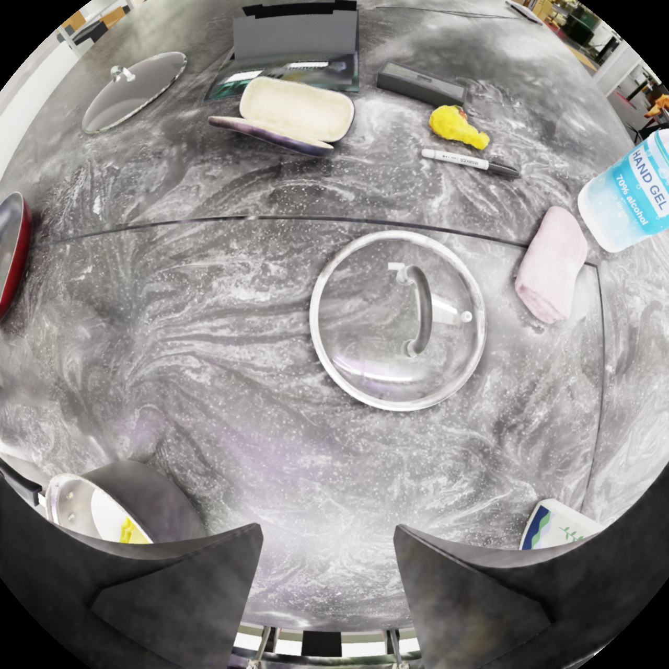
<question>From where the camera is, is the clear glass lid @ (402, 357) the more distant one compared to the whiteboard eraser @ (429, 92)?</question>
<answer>no</answer>
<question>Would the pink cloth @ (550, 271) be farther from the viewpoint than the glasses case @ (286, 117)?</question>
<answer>no</answer>
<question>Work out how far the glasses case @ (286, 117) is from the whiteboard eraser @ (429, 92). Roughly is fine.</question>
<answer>0.19 m</answer>
